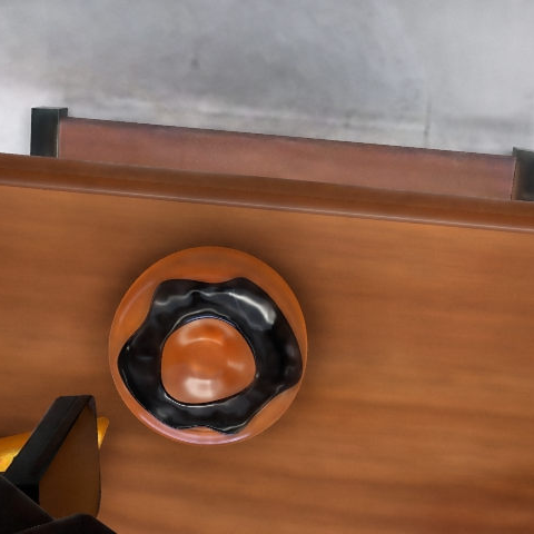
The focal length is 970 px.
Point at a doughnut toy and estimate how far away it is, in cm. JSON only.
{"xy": [195, 372], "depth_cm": 29.0}
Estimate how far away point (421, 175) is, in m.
1.003
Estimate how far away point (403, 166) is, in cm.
100.1
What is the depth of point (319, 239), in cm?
30.4
